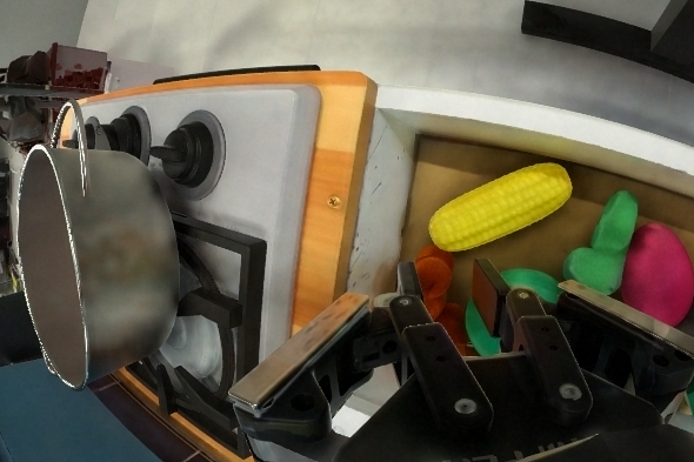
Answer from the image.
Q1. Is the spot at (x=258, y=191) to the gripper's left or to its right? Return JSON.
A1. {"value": "left"}

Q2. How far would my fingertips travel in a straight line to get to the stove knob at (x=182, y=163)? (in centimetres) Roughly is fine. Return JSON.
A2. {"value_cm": 14}

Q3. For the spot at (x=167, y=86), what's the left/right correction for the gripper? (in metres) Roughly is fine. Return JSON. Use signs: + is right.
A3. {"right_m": -0.18}

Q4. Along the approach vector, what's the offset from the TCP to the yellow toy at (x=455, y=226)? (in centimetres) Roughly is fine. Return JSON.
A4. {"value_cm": 4}

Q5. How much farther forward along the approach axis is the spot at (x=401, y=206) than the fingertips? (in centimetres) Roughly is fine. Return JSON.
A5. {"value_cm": 7}

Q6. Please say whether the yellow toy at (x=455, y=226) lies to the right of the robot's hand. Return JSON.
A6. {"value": true}

